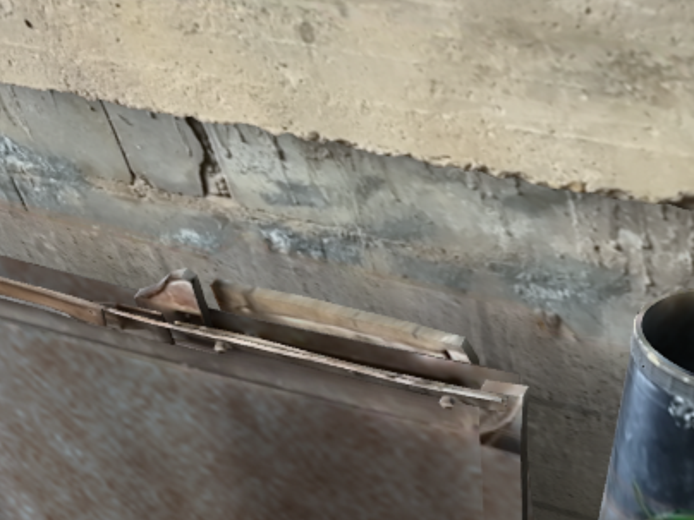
- Does the spot at (614, 426) lie beyond 1.1 m of the camera?
- yes
- the spot at (670, 146) further than 2 m from cam
- no
- Looking at this photo, what's the depth of the spot at (174, 206)?
- The depth is 1.63 m.
- In terms of distance from the camera, by what margin does the spot at (499, 429) exceed the spot at (629, 18)?
- Depth difference is 0.32 m.
- Let me know the depth of the spot at (105, 198).
- Its depth is about 1.67 m.
- How long would a straight line from the spot at (629, 18) to the spot at (670, 146) be?
- Estimated: 0.12 m.
- Quick one: depth of the spot at (234, 239)?
- About 1.62 m.
- Say how far the spot at (614, 426) is from the spot at (105, 198).
- About 0.61 m, straight-line.
